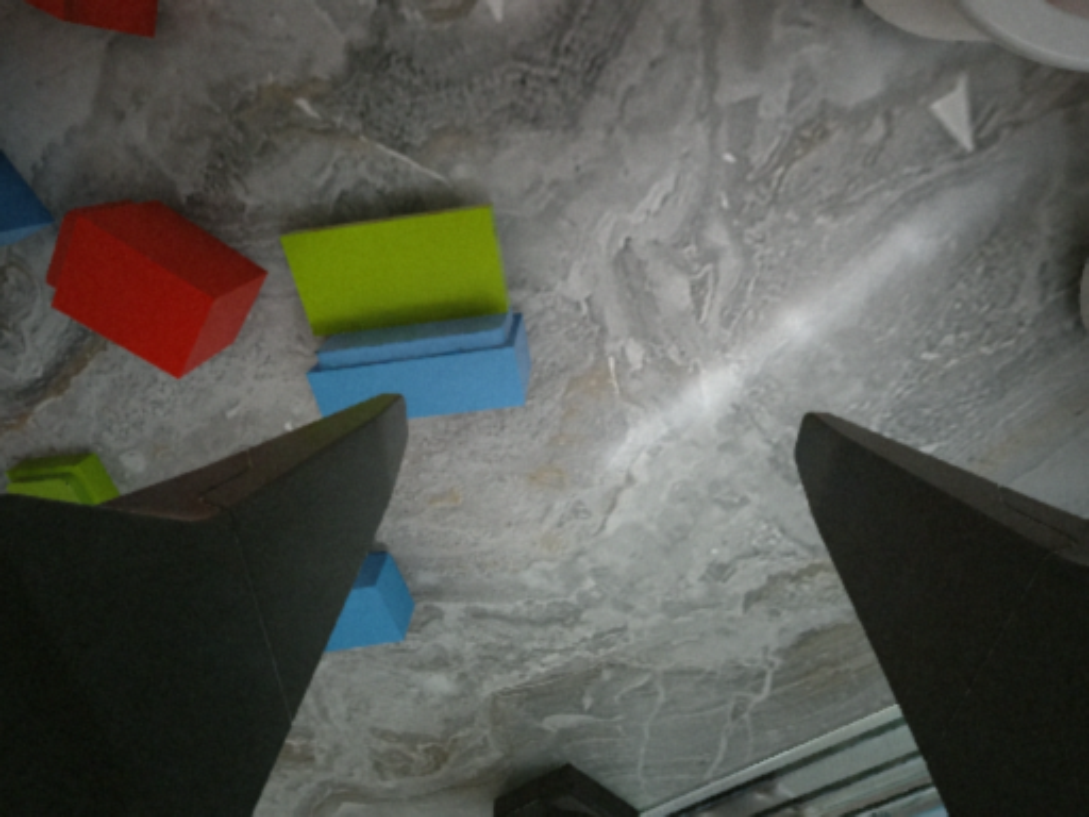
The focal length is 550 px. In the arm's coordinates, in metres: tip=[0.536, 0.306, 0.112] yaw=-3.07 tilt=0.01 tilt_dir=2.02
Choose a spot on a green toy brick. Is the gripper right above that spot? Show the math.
Green toy brick: pixel (437, 273)
Where the gripper would land: (589, 304)
Offset right in the picture ≈ -0.047 m
Offset up in the picture ≈ 0.012 m
Picture right, in the arm's axes = (cos(yaw), sin(yaw)) = (cos(-3.07), sin(-3.07)) = (-0.997, -0.072)
Picture up, in the arm's axes = (-sin(yaw), cos(yaw)) = (0.072, -0.997)
Move = offset right * picture right + offset up * picture up = -0.047 * (-0.997, -0.072) + 0.012 * (0.072, -0.997) = (0.048, -0.009) m
Goal = tip + move = (0.536, 0.306) + (0.048, -0.009) = (0.584, 0.297) m
Distance to move = sqrt(0.048^2 + (-0.009)^2) = 0.049 m
Lined up (within 0.02 m)? 0.049 >= 0.02, so no
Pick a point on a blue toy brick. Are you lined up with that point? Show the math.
Blue toy brick: pixel (428, 381)
Where the gripper would land: (589, 304)
Offset right in the picture ≈ -0.048 m
Offset up in the picture ≈ -0.016 m
Picture right, in the arm's axes = (cos(yaw), sin(yaw)) = (cos(-3.07), sin(-3.07)) = (-0.997, -0.072)
Picture up, in the arm's axes = (-sin(yaw), cos(yaw)) = (0.072, -0.997)
Move = offset right * picture right + offset up * picture up = -0.048 * (-0.997, -0.072) + (-0.016) * (0.072, -0.997) = (0.047, 0.019) m
Goal = tip + move = (0.536, 0.306) + (0.047, 0.019) = (0.583, 0.325) m
Distance to move = sqrt(0.047^2 + 0.019^2) = 0.051 m
Lined up (within 0.02 m)? 0.051 >= 0.02, so no
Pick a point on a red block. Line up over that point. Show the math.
Red block: pixel (124, 245)
Where the gripper would land: (589, 304)
Offset right in the picture ≈ -0.129 m
Offset up in the picture ≈ 0.021 m
Picture right, in the arm's axes = (cos(yaw), sin(yaw)) = (cos(-3.07), sin(-3.07)) = (-0.997, -0.072)
Picture up, in the arm's axes = (-sin(yaw), cos(yaw)) = (0.072, -0.997)
Move = offset right * picture right + offset up * picture up = -0.129 * (-0.997, -0.072) + 0.021 * (0.072, -0.997) = (0.130, -0.012) m
Goal = tip + move = (0.536, 0.306) + (0.130, -0.012) = (0.666, 0.294) m
Distance to move = sqrt(0.130^2 + (-0.012)^2) = 0.131 m
Lined up before moving (within 0.02 m)? 0.131 >= 0.02, so no
